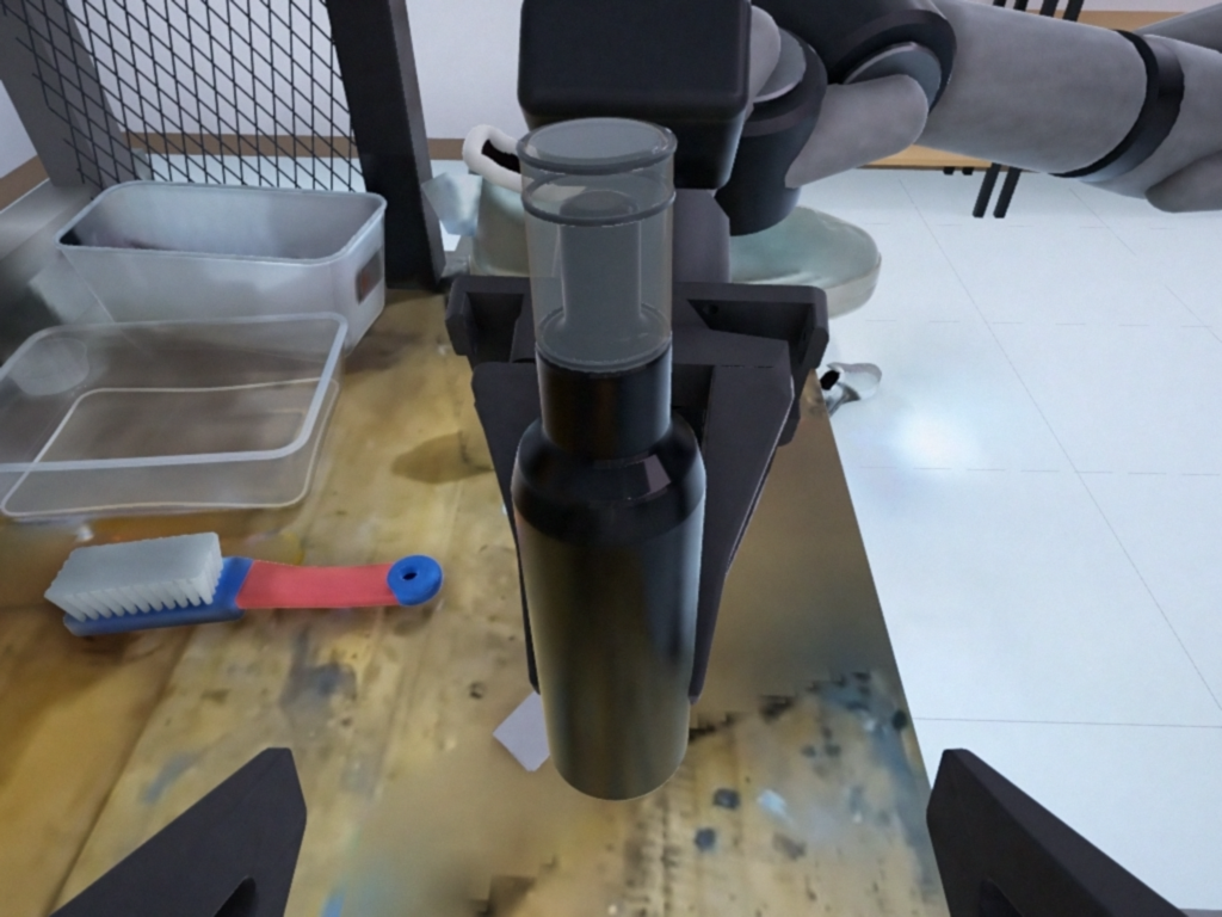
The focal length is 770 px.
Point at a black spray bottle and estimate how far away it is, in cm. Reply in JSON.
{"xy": [598, 670], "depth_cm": 15.6}
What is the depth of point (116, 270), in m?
0.441
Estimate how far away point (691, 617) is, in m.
0.162
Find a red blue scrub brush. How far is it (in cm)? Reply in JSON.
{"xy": [98, 602], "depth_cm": 31.6}
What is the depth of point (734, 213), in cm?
27.2
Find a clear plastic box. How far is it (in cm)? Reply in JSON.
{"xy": [144, 439], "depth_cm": 42.4}
